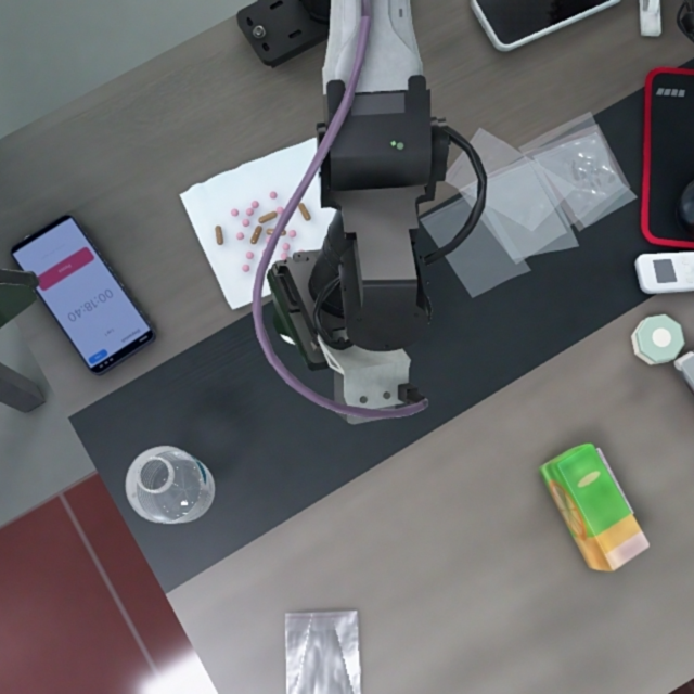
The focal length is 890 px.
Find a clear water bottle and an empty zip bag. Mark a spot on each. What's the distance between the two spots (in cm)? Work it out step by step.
Clear water bottle: at (159, 473), depth ≈ 87.1 cm
Empty zip bag: at (522, 188), depth ≈ 93.6 cm
Difference across the image ≈ 46.9 cm
Depth difference = 93.6 - 87.1 = 6.5 cm
Straight-line distance = √(difference across the image² + depth difference²) = √(46.9² + 6.5²) = 47.3 cm
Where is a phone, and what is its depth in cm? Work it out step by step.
Pixel: (98, 321)
Edges: (39, 229), (127, 358)
Size in pixels = √((127 - 39)² + (358 - 229)²) = 156 px
Actual size ≈ 16.6 cm
Distance = focal length · actual size / size in pixels = 890 · 16.6 / 156 = 94.7 cm
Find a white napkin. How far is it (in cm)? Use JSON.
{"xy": [254, 185], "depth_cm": 94.1}
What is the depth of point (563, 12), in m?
0.978
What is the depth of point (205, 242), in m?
0.926
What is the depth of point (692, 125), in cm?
96.0
